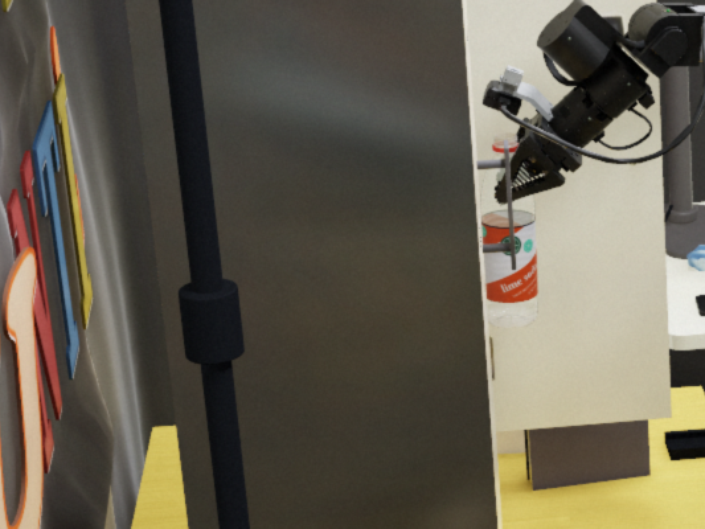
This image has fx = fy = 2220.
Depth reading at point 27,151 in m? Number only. 2.35
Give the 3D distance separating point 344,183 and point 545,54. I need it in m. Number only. 0.44
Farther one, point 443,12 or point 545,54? point 545,54
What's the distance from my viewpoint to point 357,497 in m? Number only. 2.27
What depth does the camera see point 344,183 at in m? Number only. 2.15
